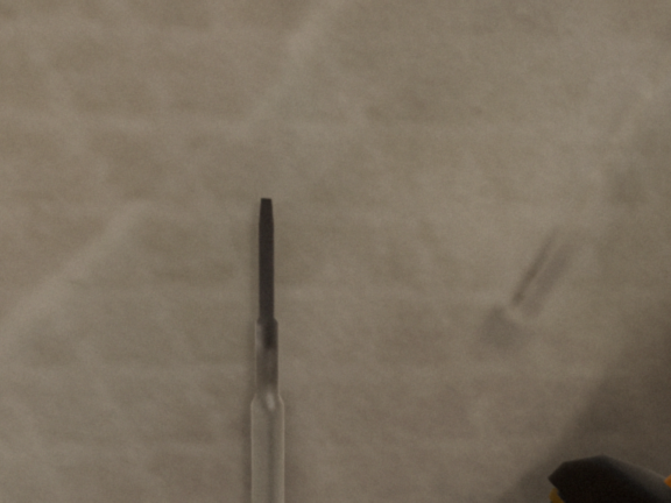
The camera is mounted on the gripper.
How far is the thin screwdriver at (273, 424) located from the point at (39, 359)? (in inches) Answer in a sentence.
=> The straight-line distance between the thin screwdriver at (273, 424) and the point at (39, 359) is 1.8 in.
Looking at this photo, what's the depth of the thin screwdriver at (273, 424)? (in inches) Answer in a sentence.
=> In camera coordinates, the thin screwdriver at (273, 424) has a depth of 6.5 in.
What's the distance from my viewpoint to the point at (410, 224)? (in inches) Answer in a sentence.
=> The distance from the camera to the point at (410, 224) comes out to 6.6 in.
